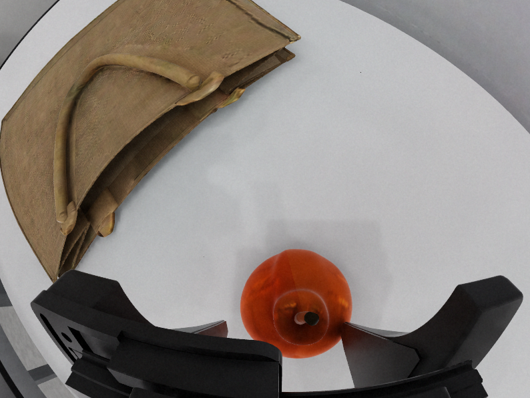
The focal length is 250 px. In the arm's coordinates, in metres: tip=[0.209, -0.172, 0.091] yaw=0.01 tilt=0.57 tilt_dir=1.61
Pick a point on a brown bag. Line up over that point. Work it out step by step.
Brown bag: pixel (133, 79)
Where the gripper would land: (285, 308)
Offset right in the image ≈ -0.155 m
Offset up in the image ≈ 0.201 m
Image right, in the arm's axes = (cos(yaw), sin(yaw)) = (cos(0.01), sin(0.01)) = (1.000, 0.010)
Image up, in the arm's axes = (-sin(yaw), cos(yaw)) = (-0.010, 1.000)
Move = offset right · image right + offset up · image up = -0.155 · (1.000, 0.010) + 0.201 · (-0.010, 1.000) = (-0.157, 0.199) m
Target = tip + move = (0.209, -0.172) + (-0.157, 0.199) = (0.052, 0.027) m
Length of the move = √((-0.157)² + 0.199²) = 0.253 m
Already lined up (within 0.02 m)? 0.253 ≥ 0.02, so no
